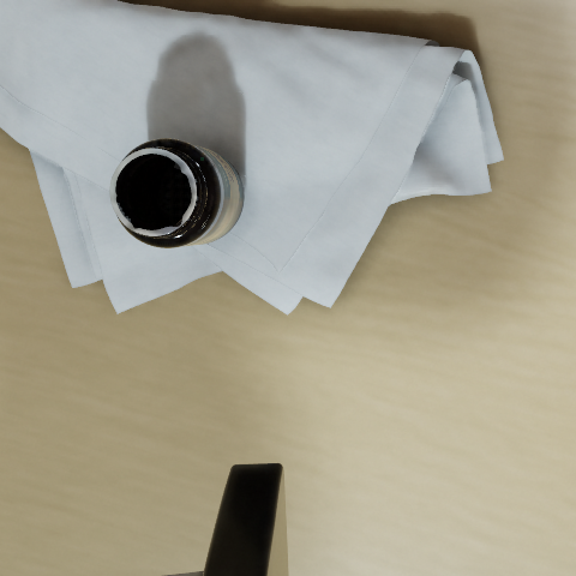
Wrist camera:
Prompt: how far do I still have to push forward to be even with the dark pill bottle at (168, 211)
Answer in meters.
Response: 0.362 m

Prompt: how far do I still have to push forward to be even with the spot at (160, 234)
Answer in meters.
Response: 0.277 m

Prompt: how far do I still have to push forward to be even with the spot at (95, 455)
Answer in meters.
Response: 0.355 m

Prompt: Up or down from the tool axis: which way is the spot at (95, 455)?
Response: down

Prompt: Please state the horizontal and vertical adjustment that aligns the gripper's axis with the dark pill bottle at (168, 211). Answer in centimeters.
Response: left by 12.5 cm, then down by 2.8 cm

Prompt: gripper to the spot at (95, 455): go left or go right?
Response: left

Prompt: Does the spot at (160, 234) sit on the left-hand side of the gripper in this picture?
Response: yes

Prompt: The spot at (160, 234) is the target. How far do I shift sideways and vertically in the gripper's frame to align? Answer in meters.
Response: left by 0.114 m, then down by 0.021 m

